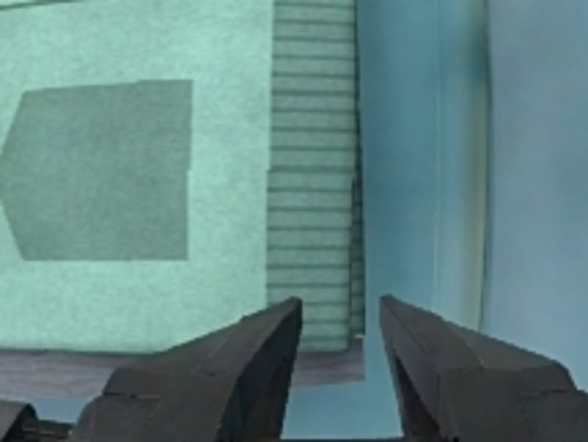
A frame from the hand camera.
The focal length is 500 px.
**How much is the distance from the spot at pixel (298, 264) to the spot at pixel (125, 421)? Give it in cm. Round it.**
11cm

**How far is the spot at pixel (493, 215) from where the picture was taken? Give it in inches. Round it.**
12in

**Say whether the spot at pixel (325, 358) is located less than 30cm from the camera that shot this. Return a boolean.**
true

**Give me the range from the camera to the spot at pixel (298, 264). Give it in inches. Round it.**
7in

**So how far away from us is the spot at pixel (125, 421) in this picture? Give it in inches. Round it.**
3in

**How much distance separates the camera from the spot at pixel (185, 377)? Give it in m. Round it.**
0.09m

